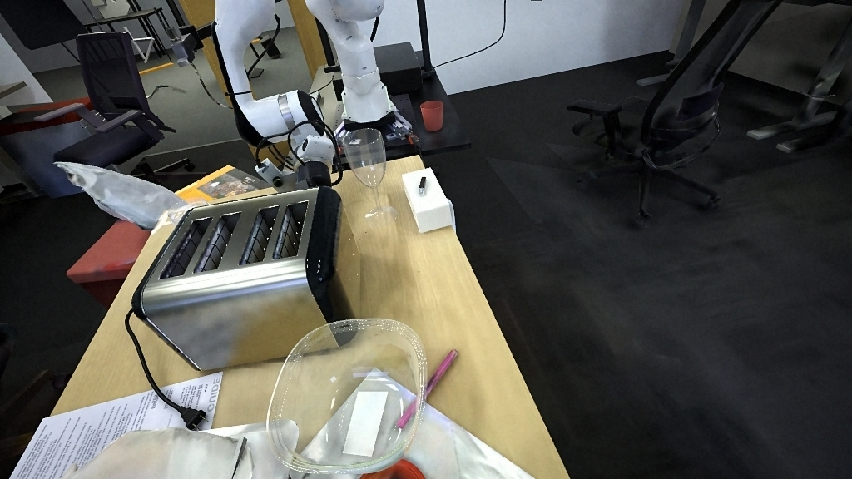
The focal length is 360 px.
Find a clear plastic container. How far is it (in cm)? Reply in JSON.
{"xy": [329, 379], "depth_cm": 53.7}
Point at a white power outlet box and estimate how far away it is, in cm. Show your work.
Location: (433, 200)
Edge pixels: (410, 205), (444, 193)
Size in the image = sqrt((444 - 410)^2 + (205 - 193)^2) = 36 px
Real size ≈ 8.1 cm
Depth = focal length * real size / size in the image = 360 * 8.1 / 36 = 81.0 cm
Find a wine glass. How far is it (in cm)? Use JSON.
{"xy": [361, 154], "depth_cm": 71.0}
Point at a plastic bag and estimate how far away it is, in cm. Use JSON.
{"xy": [140, 195], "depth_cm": 107.0}
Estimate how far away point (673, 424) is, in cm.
112.7
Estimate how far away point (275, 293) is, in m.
0.496
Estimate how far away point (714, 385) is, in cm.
119.9
